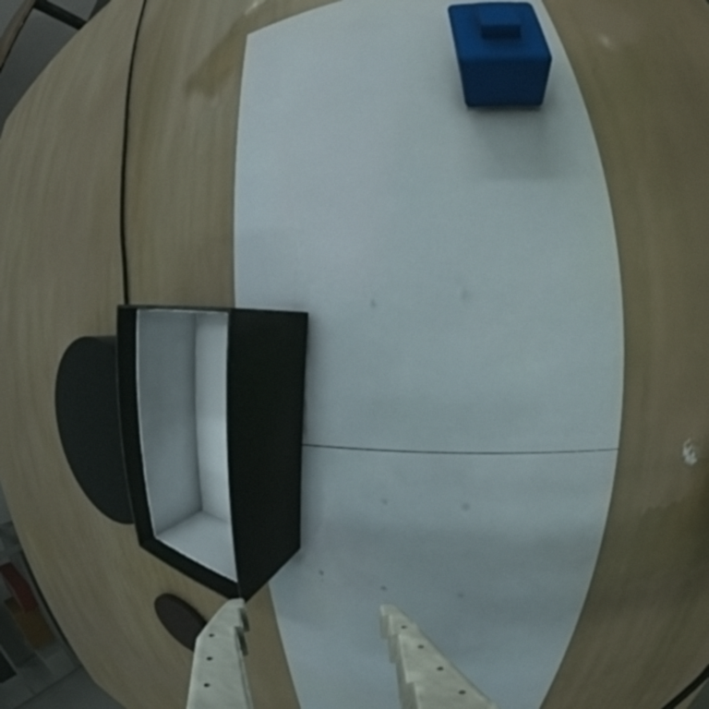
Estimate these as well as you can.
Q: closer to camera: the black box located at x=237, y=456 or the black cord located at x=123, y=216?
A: black box
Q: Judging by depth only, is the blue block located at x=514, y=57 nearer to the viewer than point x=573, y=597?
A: Yes
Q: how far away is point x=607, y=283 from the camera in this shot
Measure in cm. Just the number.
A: 14
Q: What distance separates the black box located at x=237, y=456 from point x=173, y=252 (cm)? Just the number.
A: 16
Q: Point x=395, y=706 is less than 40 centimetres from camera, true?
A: Yes
